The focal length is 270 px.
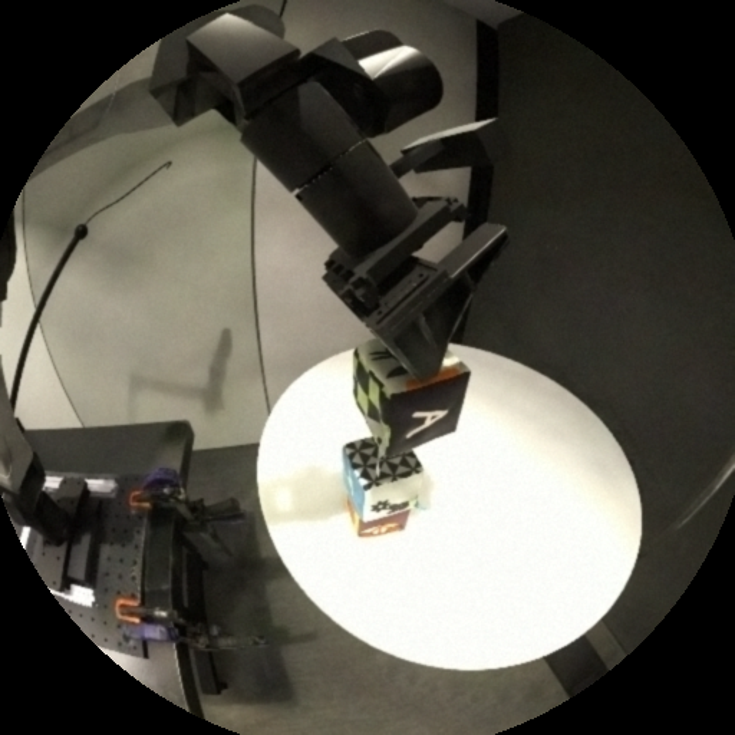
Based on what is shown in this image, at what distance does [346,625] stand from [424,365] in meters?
0.35

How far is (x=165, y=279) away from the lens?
817mm

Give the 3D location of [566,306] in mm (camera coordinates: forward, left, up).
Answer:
(827, -777, 238)

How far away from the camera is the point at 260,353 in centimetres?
114.3

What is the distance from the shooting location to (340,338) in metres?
1.25

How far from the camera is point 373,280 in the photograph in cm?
13.9

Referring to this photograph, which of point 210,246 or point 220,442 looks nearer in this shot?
point 210,246

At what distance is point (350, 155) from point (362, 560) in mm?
446

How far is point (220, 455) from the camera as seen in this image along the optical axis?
1.28m

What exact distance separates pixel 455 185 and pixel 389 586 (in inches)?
56.66

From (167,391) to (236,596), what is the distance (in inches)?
38.15

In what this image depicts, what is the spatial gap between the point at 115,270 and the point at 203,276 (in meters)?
0.42

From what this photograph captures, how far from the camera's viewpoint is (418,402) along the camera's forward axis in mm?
191

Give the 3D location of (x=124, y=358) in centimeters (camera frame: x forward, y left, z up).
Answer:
(87.5, 112.3, 4.3)

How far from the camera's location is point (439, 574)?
302mm

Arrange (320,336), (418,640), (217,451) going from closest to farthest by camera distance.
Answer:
(418,640)
(320,336)
(217,451)

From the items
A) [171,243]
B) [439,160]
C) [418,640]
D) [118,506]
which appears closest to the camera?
[439,160]

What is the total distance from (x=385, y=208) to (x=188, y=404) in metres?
1.36

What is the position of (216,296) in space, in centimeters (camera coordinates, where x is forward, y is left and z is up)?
(94.1, 61.4, 28.8)

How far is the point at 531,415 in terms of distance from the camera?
0.65m

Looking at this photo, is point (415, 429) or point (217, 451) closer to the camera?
point (415, 429)

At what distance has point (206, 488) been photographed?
107.9cm

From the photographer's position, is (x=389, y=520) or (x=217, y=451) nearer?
(x=389, y=520)
